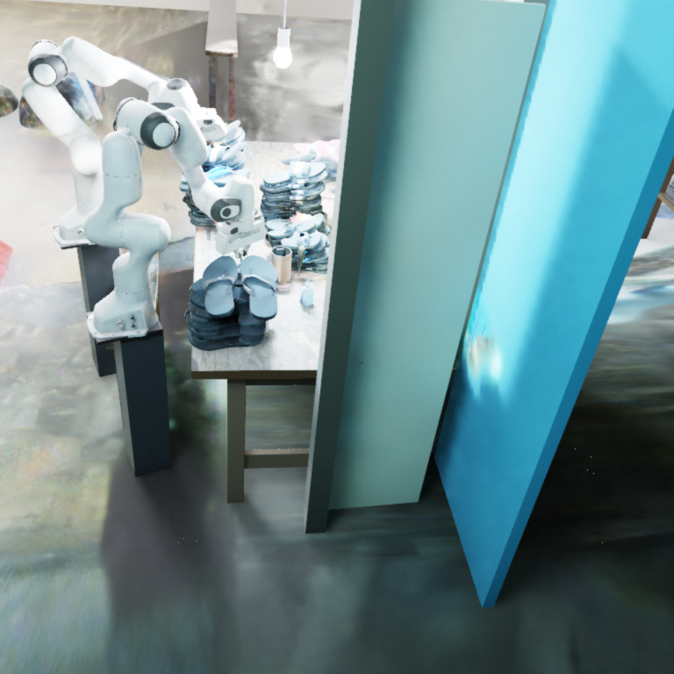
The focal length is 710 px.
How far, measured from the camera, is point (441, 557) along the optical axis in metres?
2.490

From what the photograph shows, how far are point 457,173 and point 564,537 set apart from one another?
4.871ft

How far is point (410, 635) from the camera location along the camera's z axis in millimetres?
2244

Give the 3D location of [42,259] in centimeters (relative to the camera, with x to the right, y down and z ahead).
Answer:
(-158.4, -41.8, 379.6)

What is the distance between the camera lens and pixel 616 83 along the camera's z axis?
1535 millimetres

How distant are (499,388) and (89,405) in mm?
1715

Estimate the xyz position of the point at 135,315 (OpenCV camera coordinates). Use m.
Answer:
(-0.641, -0.068, 2.246)

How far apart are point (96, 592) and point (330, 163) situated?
79.62 inches

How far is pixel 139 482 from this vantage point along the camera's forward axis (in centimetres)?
264.5

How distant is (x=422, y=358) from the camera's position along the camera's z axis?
223.7cm

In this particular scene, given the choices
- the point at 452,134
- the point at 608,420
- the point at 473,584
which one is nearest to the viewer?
the point at 452,134

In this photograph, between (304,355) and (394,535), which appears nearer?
(304,355)

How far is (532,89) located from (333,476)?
142.0 cm

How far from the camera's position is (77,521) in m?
2.482

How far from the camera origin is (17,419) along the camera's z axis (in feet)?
9.347

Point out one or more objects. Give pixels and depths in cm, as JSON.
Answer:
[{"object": "grey strap flip flop", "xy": [216, 297], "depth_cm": 215.2}]

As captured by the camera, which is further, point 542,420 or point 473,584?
point 473,584

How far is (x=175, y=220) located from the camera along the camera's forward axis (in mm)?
4253
